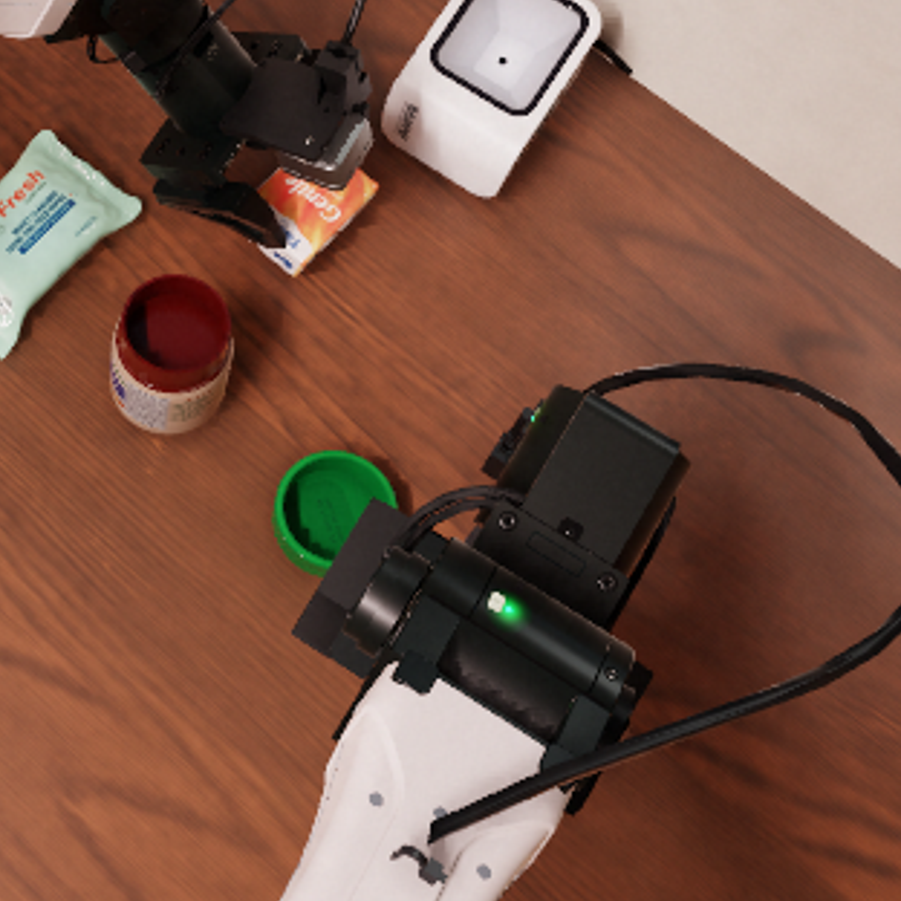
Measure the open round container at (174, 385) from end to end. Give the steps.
Physical span: about 9.3 cm
Endpoints: (171, 274), (171, 433)
Span in pixels = 433 - 274 = 159 px
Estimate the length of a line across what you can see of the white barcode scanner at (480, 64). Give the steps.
Physical span: about 8.8 cm
Endpoints: (430, 31), (551, 112)
Span in pixels = sqrt((551 - 430)^2 + (112 - 31)^2) = 146 px
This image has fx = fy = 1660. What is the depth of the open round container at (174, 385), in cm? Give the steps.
Depth = focal length * physical span / span in pixels = 1660 * 9.3 / 159 = 97.1 cm
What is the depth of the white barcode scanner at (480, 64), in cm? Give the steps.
Depth = focal length * physical span / span in pixels = 1660 * 8.8 / 146 = 100.1 cm
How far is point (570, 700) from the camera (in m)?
0.489
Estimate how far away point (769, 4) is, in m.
0.982
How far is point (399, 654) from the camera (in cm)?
48.2
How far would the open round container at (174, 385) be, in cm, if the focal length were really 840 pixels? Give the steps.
Depth = focal length * physical span / span in pixels = 840 * 9.3 / 159 = 49.1 cm
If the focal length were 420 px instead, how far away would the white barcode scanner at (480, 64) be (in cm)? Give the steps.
Depth = focal length * physical span / span in pixels = 420 * 8.8 / 146 = 25.3 cm
